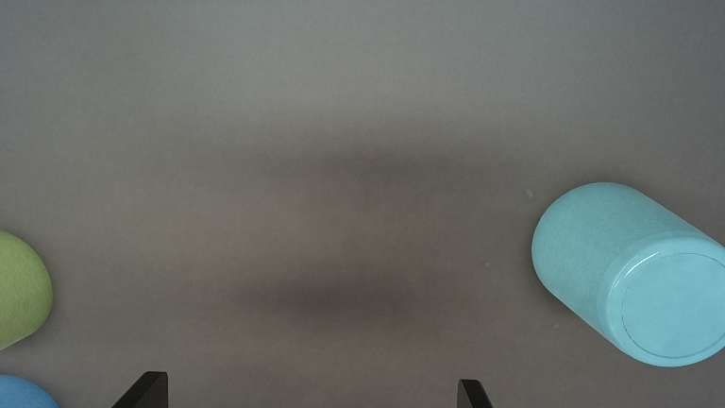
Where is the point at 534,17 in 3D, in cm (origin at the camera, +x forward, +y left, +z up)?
(25.5, -8.9, 9.6)

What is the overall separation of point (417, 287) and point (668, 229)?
0.437ft

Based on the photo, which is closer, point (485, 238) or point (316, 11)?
point (316, 11)

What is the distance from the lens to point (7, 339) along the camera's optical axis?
27.7 centimetres

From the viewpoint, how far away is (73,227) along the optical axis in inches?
11.52

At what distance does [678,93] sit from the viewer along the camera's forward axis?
260mm

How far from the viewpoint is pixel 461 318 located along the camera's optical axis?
294mm

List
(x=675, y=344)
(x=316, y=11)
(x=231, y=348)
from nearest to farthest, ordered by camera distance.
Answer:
1. (x=675, y=344)
2. (x=316, y=11)
3. (x=231, y=348)

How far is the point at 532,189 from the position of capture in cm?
27.5

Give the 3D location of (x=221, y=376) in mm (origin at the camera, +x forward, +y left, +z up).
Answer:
(310, 88, -108)

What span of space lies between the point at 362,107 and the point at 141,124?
12.4 cm

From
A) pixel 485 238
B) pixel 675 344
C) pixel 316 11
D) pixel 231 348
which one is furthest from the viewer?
pixel 231 348

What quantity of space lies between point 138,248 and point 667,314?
10.77 inches

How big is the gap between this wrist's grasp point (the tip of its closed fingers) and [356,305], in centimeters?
13.4

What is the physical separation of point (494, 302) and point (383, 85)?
0.140 meters

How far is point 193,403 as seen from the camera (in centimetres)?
31.6

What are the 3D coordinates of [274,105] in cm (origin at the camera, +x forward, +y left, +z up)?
(27.1, 4.8, 5.4)

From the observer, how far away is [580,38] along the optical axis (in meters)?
0.257

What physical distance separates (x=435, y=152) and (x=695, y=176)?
0.141m

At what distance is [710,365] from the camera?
29.4cm

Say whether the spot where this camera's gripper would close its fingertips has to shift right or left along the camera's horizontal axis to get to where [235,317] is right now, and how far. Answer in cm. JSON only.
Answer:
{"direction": "left", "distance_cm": 6.2}

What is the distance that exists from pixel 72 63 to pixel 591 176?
0.290 m

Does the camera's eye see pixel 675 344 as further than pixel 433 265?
No

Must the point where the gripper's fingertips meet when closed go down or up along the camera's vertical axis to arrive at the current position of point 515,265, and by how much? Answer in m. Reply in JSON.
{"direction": "up", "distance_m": 0.024}

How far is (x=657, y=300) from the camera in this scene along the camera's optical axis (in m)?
0.203

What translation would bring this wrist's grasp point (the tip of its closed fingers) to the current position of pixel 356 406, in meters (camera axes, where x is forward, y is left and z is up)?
(0.148, -0.011, -0.068)

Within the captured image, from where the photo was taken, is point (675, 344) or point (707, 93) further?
point (707, 93)
